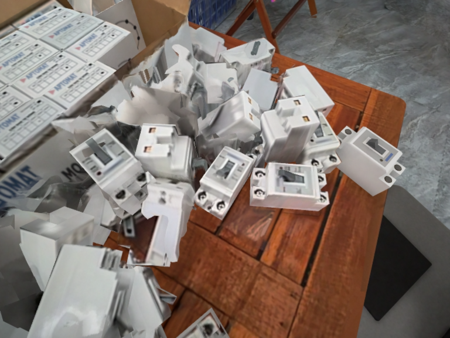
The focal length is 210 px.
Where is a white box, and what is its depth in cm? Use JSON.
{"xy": [65, 99], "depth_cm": 17.9}
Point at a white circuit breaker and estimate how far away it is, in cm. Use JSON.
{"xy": [152, 314], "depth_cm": 15.2}
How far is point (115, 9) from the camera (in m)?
0.247
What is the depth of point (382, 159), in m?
0.205
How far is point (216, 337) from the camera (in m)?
0.163
